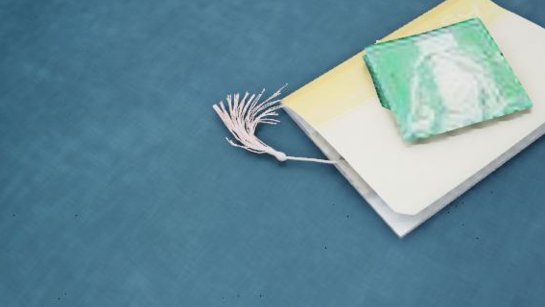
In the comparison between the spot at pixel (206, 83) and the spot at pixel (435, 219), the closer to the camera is the spot at pixel (435, 219).
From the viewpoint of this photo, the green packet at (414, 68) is 387 mm away.
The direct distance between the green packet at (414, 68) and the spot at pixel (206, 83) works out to 173 mm.
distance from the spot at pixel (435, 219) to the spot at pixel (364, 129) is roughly 83 mm
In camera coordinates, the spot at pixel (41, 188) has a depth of 401 mm.
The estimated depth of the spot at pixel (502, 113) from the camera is 363 mm.
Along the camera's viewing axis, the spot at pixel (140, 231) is 373 mm out.
